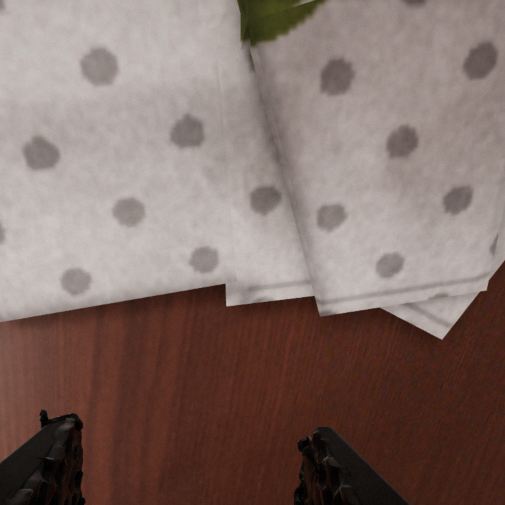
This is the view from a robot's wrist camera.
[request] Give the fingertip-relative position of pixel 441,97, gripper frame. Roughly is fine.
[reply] 6 centimeters right; 5 centimeters up; 6 centimeters forward.
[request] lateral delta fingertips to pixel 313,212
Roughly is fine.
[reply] 3 centimeters right.
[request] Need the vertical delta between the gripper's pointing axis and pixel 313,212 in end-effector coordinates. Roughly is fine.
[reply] 2 centimeters up.
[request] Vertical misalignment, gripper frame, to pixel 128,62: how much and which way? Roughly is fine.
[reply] 6 centimeters up.
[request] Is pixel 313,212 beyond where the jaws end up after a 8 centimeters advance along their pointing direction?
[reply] No.
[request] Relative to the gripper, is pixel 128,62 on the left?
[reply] Yes.
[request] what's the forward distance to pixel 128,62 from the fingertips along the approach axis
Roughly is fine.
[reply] 6 centimeters.
